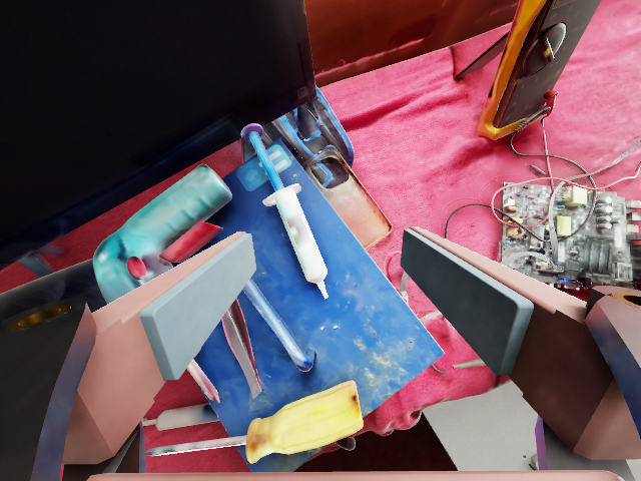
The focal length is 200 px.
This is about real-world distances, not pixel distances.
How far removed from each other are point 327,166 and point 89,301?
1.103 feet

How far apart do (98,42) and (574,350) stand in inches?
11.39

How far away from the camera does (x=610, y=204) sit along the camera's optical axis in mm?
297

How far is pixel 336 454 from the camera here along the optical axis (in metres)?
0.956

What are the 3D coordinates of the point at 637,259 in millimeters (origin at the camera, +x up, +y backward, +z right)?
(-26, -282, 450)

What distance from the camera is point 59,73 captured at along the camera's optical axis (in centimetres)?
15.2

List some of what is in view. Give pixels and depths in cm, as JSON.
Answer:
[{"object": "yellow multimeter", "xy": [522, 65], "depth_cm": 24.0}, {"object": "yellow screwdriver", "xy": [321, 414], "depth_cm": 14.4}, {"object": "syringe", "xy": [293, 228], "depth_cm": 16.1}]

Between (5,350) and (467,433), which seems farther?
(467,433)

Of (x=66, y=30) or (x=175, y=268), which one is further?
(x=66, y=30)

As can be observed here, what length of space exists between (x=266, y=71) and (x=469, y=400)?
92.2 cm

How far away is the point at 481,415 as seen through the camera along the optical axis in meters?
0.595

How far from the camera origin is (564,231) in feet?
0.927

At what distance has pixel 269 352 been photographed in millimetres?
171

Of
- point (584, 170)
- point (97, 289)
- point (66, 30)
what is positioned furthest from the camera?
point (584, 170)

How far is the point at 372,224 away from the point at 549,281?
0.258 metres

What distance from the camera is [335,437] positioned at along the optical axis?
141 mm

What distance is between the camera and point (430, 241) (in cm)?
7.7

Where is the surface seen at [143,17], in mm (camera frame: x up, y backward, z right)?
(166, -148, -132)
